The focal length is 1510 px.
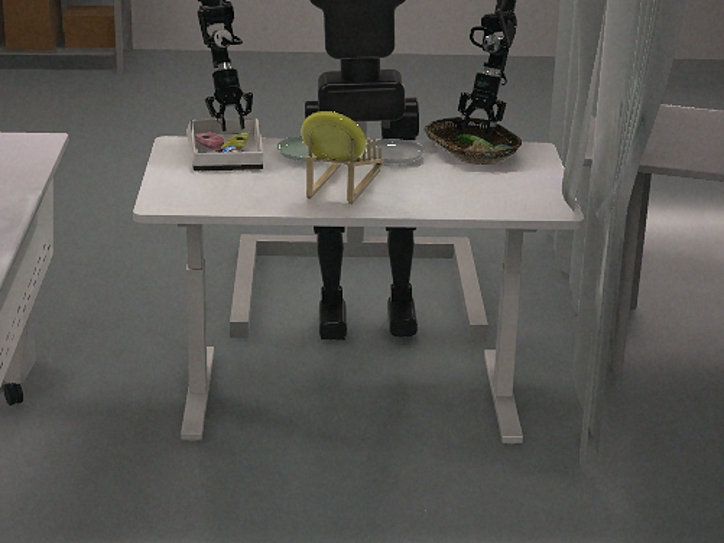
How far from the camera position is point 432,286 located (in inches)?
209.25

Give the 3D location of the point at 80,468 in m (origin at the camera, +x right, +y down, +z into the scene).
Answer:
(-0.779, 0.545, 4.174)

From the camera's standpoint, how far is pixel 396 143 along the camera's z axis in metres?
4.501

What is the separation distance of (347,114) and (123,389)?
108.3 centimetres

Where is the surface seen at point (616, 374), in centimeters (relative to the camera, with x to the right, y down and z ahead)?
(80.1, 32.5, 475.4)

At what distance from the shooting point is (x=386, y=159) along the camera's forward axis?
4.341m

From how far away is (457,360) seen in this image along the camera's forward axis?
15.796 ft

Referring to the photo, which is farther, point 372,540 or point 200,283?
point 200,283

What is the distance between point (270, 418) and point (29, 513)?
80.1 cm

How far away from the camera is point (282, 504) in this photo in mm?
4037

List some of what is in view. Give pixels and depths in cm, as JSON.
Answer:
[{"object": "wooden plate rack", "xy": [366, 181], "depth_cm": 418.6}, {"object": "yellow plate", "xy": [330, 139], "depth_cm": 402.9}]

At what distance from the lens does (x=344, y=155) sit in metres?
4.059

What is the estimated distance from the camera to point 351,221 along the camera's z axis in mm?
3996

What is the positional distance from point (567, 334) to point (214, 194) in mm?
1458

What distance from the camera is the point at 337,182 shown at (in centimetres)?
422.3

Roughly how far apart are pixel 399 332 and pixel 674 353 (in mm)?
893

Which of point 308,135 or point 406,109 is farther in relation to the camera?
point 406,109

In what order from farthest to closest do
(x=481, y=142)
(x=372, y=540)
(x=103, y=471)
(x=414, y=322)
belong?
(x=414, y=322), (x=481, y=142), (x=103, y=471), (x=372, y=540)
